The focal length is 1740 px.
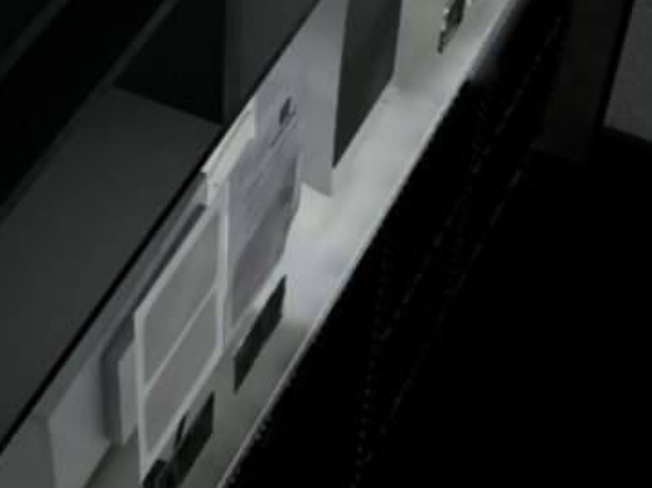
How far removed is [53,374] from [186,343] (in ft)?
1.175

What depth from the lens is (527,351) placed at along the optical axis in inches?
140.86

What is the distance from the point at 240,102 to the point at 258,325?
451 mm

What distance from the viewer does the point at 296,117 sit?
77.68 inches

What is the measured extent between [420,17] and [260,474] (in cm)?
86.4

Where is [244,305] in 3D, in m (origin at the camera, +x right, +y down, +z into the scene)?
(-0.096, 0.073, 2.046)

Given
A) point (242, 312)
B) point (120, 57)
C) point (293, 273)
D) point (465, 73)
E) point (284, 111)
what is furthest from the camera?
point (465, 73)

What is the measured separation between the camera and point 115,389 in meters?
2.147

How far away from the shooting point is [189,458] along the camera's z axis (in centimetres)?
205.4

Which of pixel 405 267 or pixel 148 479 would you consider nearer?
pixel 148 479

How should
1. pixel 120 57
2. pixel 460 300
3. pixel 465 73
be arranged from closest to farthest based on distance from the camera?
pixel 120 57, pixel 465 73, pixel 460 300

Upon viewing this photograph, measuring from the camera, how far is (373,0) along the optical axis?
7.220 feet

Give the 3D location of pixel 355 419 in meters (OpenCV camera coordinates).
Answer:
(0.049, 0.299, 2.963)

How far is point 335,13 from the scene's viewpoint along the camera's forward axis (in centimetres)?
202.0

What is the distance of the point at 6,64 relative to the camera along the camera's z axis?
1228mm

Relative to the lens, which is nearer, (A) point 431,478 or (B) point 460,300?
(A) point 431,478

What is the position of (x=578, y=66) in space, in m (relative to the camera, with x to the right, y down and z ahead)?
(0.543, -0.383, 3.745)

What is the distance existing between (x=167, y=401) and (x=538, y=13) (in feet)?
5.233

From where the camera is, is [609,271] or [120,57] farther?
[609,271]

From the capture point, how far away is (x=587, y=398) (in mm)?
3507

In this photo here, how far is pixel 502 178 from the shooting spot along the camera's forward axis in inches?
139.62

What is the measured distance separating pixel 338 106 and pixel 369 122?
0.200m

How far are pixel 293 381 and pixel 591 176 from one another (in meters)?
1.685
